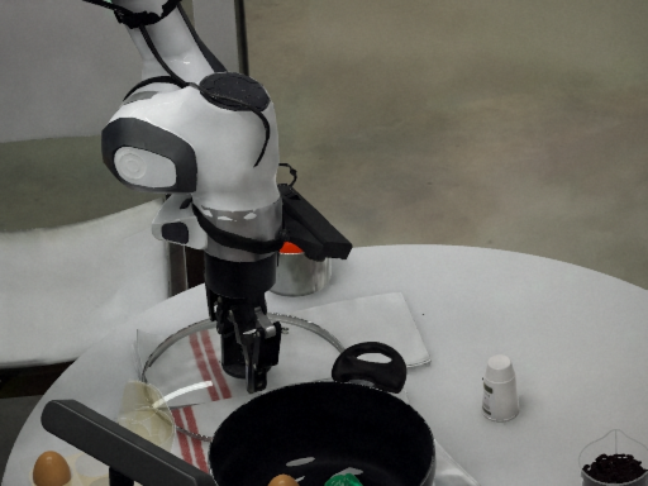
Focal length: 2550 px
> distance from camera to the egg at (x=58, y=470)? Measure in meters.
Approximately 2.79 m.
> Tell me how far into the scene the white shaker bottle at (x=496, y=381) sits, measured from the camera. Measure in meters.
Approximately 2.87 m.
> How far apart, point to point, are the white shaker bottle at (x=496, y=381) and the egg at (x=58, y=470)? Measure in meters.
Approximately 0.50 m.
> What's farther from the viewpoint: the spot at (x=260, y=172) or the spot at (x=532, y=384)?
The spot at (x=532, y=384).
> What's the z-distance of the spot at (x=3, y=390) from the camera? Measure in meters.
Approximately 3.70 m.
